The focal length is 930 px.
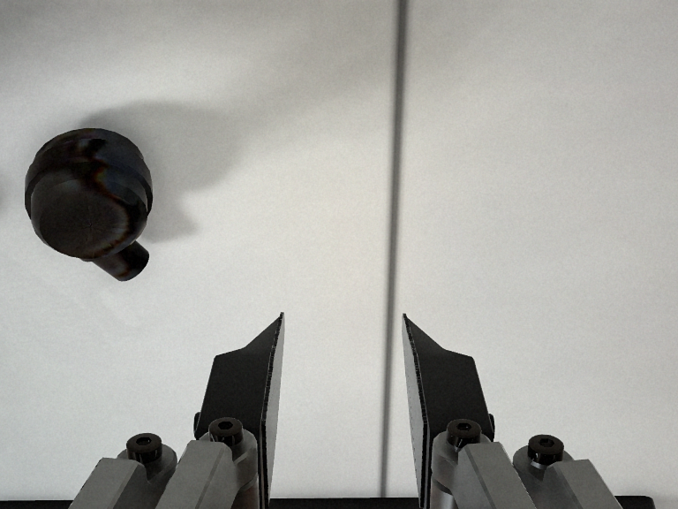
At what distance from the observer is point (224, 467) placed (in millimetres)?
141

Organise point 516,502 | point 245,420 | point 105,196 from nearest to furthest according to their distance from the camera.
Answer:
point 516,502 < point 245,420 < point 105,196

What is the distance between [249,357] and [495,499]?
0.223 ft

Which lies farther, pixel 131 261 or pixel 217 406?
pixel 131 261

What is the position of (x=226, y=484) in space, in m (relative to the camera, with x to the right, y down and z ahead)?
(-0.017, 0.035, 0.142)

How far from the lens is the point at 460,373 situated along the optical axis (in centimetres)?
17.6

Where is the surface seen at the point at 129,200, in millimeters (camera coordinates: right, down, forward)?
(-67, -17, 297)

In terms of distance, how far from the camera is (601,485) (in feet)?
0.431

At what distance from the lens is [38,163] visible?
0.299 m

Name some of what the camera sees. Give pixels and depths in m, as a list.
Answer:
- black caster [75, 194]: 0.291 m

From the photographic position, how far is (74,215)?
0.976 feet

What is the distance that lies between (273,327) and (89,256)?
0.132 meters

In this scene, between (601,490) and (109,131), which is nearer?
(601,490)

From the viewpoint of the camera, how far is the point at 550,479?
13.8 centimetres

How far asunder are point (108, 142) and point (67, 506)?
0.261 meters

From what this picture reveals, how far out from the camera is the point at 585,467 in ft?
0.444

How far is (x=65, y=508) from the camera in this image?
1.595 ft

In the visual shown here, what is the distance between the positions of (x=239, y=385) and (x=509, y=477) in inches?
2.31
